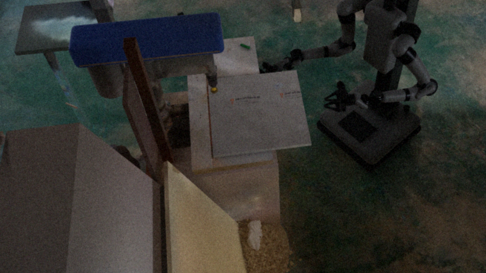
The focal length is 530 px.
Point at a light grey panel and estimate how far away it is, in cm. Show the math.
Location: (273, 112)
Edges: (210, 118), (304, 107)
Apparent size = sqrt((304 - 210)**2 + (118 - 107)**2) = 95 px
Actual size ~ 43.9 cm
Distance = focal length * actual size / apparent size = 530 * 43.9 / 95 = 244.9 cm
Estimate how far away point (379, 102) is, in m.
2.579
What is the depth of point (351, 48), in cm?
288.1
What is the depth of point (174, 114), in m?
2.580
